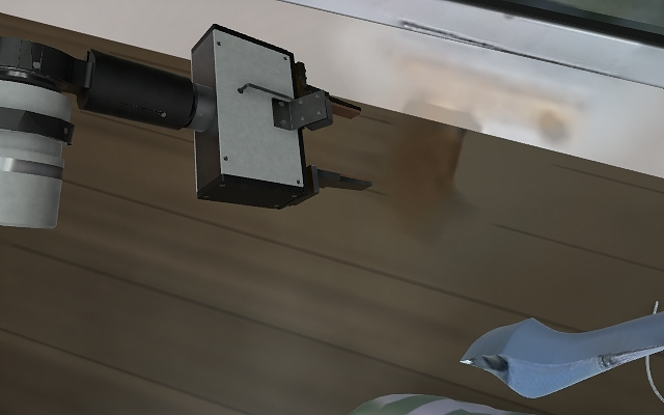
[request] Camera-wise, point (303, 153) or point (102, 57), which is closer?
[reply] point (102, 57)
[request] Guess how far point (180, 80) is from the lens.
[reply] 39.6 centimeters
[request] Guess how far point (211, 155) is from the lens.
[reply] 41.0 centimeters
[request] does point (102, 110) sit further than 20 centimeters away from the lens
[reply] yep
[request] What distance is point (251, 83) from the camera at?
[reply] 44.0 centimeters
[request] Length of the straight line joining point (180, 80) and point (176, 116)?
[reply] 2.8 centimeters
[request] distance from camera to point (176, 116)?
[reply] 39.6 centimeters
